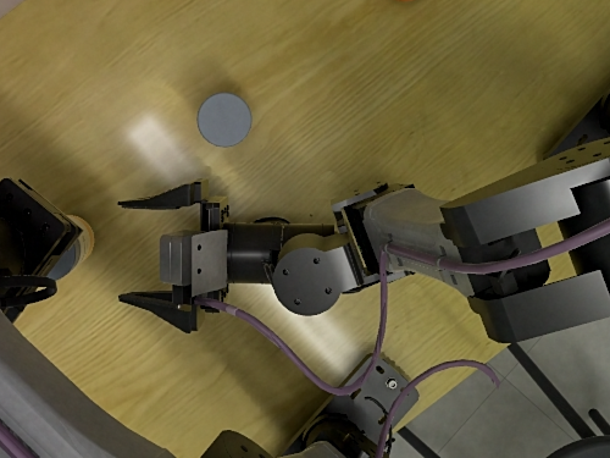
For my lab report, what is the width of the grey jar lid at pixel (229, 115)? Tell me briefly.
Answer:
2.0 inches, roughly.
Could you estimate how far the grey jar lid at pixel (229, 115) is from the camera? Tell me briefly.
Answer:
Depth: 26.1 inches.
